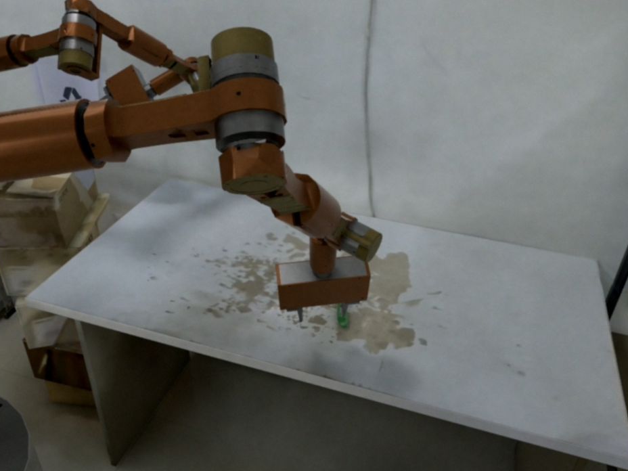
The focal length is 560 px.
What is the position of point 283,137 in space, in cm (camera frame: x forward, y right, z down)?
(50.0, -2.8, -8.8)

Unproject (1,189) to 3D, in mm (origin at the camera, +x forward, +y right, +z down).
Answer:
(1378, -774, -115)

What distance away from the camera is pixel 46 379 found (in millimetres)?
1729

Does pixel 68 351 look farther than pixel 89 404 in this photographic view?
No

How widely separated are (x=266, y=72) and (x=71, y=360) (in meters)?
1.426

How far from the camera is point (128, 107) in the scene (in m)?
0.511

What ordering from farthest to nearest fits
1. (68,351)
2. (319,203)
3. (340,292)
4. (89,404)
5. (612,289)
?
(89,404), (68,351), (612,289), (340,292), (319,203)

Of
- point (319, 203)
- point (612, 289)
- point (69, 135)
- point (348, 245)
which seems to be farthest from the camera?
point (612, 289)

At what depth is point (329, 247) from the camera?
2.788 ft

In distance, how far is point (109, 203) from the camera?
1.745m

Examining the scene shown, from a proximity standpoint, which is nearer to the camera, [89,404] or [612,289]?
[612,289]

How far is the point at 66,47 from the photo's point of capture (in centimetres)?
106.9

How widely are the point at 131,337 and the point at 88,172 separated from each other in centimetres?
49.8

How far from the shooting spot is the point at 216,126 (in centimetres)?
49.6

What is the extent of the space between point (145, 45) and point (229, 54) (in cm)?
82.7

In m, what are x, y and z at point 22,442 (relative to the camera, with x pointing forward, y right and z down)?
(1.328, -0.691, 0.491)

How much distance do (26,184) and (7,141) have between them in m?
1.036

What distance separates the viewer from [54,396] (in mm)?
1837

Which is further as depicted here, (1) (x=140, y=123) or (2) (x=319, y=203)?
(2) (x=319, y=203)

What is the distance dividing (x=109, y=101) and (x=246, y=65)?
0.441 feet

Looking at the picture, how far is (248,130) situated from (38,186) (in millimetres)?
1153

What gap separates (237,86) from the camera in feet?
1.586

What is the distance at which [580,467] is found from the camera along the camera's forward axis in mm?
1107
